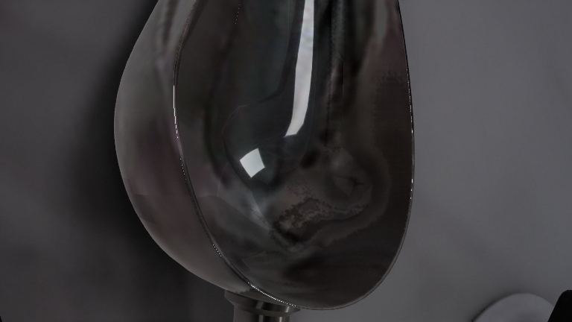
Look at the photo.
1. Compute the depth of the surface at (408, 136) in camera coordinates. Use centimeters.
20.5 centimeters
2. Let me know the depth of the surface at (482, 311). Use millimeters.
310 millimeters
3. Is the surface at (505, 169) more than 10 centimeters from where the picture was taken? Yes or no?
yes
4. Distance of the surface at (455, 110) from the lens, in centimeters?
30.4 centimeters
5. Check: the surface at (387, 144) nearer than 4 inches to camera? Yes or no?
no
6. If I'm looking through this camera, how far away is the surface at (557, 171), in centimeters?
38.7 centimeters
